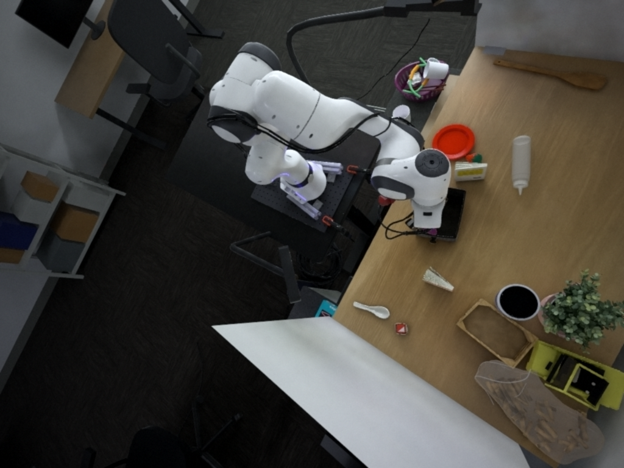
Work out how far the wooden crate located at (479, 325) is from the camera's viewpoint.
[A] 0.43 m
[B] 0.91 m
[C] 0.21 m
[B]
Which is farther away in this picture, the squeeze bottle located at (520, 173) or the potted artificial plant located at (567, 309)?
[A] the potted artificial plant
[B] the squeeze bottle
[B]
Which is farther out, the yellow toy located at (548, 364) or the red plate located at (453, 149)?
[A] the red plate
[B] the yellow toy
[A]
